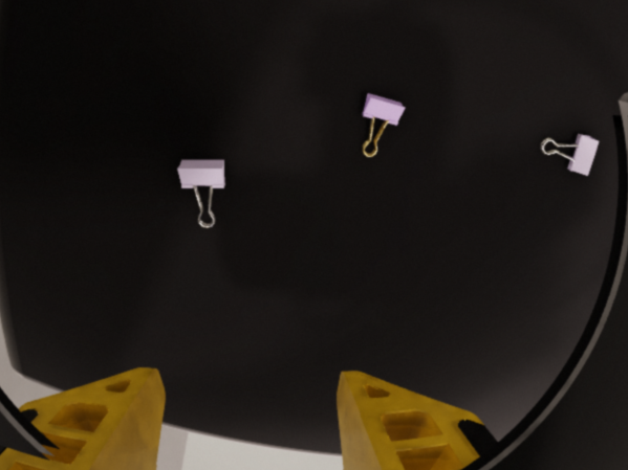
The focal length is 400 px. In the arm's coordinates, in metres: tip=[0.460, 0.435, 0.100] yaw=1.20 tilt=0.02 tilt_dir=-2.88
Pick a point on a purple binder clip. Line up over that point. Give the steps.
Purple binder clip: pixel (192, 177)
Spot straight below the gripper: (262, 210)
Offset right in the image ≈ -0.030 m
Offset up in the image ≈ 0.019 m
Image right, in the arm's axes = (cos(yaw), sin(yaw)) = (cos(1.20), sin(1.20)) = (0.362, 0.932)
Image up, in the arm's axes = (-sin(yaw), cos(yaw)) = (-0.932, 0.362)
Move = offset right × image right + offset up × image up = -0.030 × (0.362, 0.932) + 0.019 × (-0.932, 0.362) = (-0.029, -0.021) m
Goal = tip + move = (0.460, 0.435) + (-0.029, -0.021) = (0.431, 0.414) m
Distance to move = √((-0.029)² + (-0.021)²) = 0.036 m
Already lined up (within 0.02 m)? 0.036 ≥ 0.02, so no
